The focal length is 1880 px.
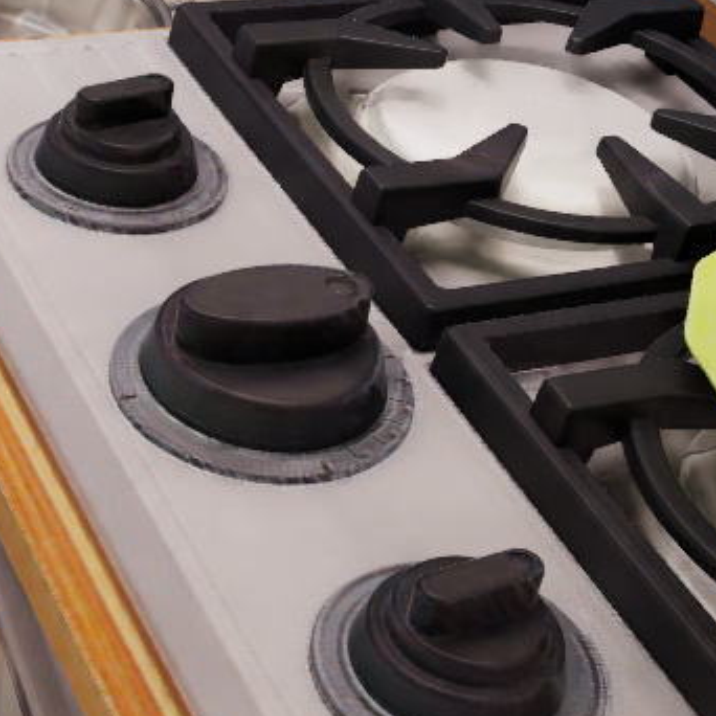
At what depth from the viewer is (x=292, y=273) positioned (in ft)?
1.172

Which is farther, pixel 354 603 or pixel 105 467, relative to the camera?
pixel 105 467

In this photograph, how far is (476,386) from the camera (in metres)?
0.363

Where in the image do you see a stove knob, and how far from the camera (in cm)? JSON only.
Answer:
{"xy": [409, 645], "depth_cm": 29.5}

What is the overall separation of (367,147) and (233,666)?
0.152 metres

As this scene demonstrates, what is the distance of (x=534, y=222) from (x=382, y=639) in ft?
0.438

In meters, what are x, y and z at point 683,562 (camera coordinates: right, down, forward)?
(0.059, 0.037, 0.343)

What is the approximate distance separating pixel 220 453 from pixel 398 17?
175 millimetres

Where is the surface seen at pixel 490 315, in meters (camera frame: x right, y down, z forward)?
(0.027, -0.009, 0.385)

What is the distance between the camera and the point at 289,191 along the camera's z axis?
0.421m

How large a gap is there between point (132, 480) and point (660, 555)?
0.306 ft

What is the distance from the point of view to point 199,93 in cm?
45.4

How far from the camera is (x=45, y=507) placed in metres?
0.343

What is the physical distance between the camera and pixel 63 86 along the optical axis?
44.6 centimetres

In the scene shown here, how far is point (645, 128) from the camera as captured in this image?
0.464 m

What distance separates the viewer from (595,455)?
0.364 m

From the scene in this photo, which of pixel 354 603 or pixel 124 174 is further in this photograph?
pixel 124 174
